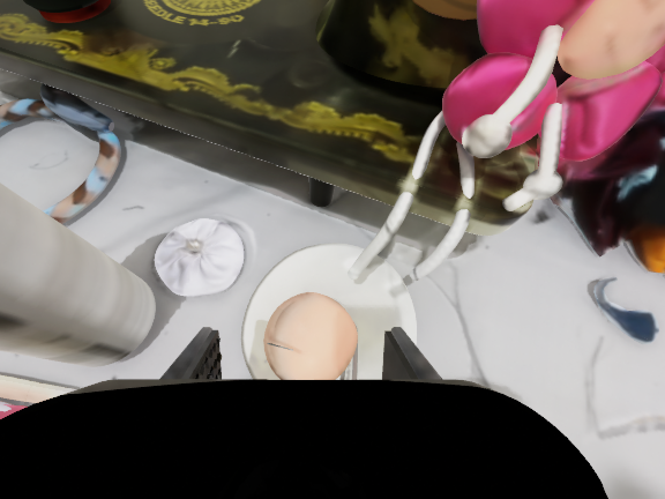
* **sensor-to-small dark blue scrap at (x=644, y=328) distance (cm):** 17.6
* **estimated 3D distance, the small dark blue scrap at (x=644, y=328) to the peach pincushion at (x=321, y=352) (cm):** 17.1
* **how much farther the peach pincushion at (x=321, y=352) is than the pink satin doll at (x=604, y=90) (cm):** 3.5
* **deeper of the white fabric flower at (x=202, y=252) and pixel (x=338, y=81):** white fabric flower at (x=202, y=252)
* **more distant: pixel (x=105, y=9) or pixel (x=642, y=261):** pixel (x=642, y=261)
